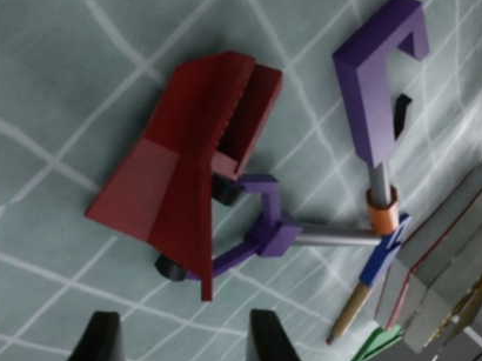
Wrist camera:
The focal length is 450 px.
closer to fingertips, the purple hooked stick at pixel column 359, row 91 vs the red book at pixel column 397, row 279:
The purple hooked stick.
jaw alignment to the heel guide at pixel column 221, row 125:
Right by 0.4 inches, then up by 1.6 inches.
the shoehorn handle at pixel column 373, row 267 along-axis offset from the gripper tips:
9.1 inches.
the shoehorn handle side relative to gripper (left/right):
Right.
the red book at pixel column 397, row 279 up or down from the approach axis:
Down.
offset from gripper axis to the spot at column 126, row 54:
Left by 0.6 inches, then up by 2.2 inches.
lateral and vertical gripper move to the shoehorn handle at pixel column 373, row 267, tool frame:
Right by 6.6 inches, then down by 6.9 inches.
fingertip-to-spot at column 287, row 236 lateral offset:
Right by 1.9 inches.
